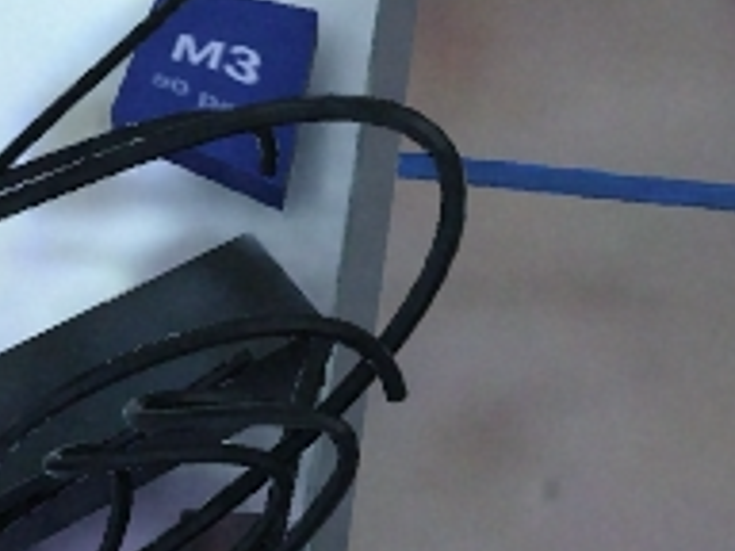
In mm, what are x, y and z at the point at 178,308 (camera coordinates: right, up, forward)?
(-53, -9, 501)

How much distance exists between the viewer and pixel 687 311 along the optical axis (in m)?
0.438

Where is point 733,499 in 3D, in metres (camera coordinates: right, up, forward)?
(0.085, -0.052, 0.403)

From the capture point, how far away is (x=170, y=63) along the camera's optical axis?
0.589 metres

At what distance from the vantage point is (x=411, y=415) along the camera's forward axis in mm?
417

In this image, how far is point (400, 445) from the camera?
16.21 inches

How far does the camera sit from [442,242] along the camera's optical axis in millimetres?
374

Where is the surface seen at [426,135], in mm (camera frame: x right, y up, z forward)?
(12, 29, 365)

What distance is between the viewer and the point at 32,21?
2.030 ft

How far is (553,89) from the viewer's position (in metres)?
0.487

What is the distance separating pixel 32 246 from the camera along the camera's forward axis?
1.821 ft

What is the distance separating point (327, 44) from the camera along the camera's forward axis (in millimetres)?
615
